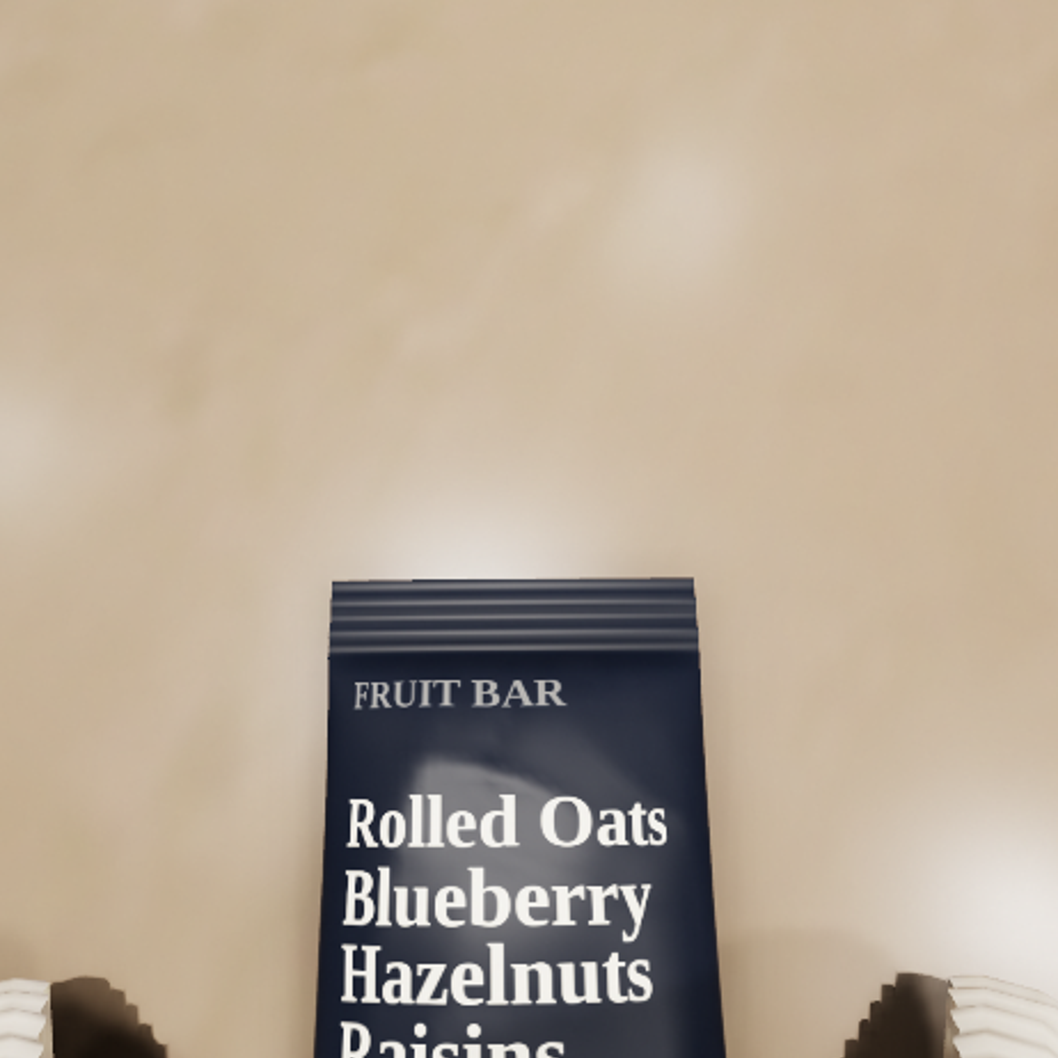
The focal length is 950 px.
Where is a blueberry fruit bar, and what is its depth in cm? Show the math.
Pixel: (582, 1029)
Opposite edges: (323, 870), (712, 870)
Size in the image = 712 - 323 = 389 px
Physical size ≈ 5.8 cm
Distance from the camera = focal length × physical size / size in the image = 950 × 5.8 / 389 = 14.2 cm
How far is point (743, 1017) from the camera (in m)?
0.144
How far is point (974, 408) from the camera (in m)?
0.180
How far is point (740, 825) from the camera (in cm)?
15.4
